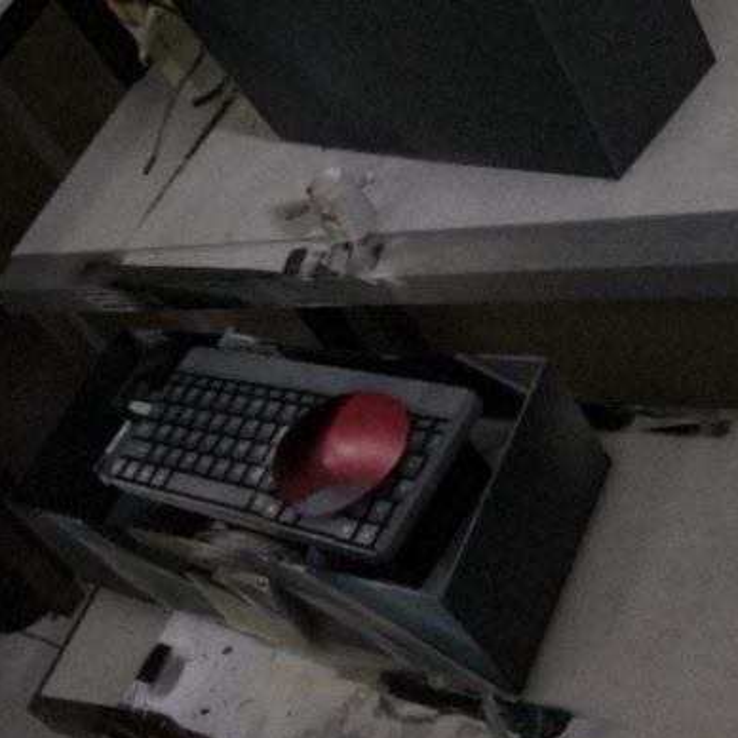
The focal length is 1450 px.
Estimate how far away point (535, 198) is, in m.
0.94
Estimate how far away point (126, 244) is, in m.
1.22
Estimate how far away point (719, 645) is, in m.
0.86
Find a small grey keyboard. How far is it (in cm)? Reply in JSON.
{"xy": [213, 392], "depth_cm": 107.5}
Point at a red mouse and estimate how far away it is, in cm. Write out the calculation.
Pixel: (307, 472)
Edge pixels: (287, 504), (394, 397)
Apparent size = sqrt((394 - 287)^2 + (504 - 397)^2) = 151 px
Physical size: about 10.0 cm
Depth = focal length * physical size / apparent size = 1450 * 10.0 / 151 = 96.0 cm
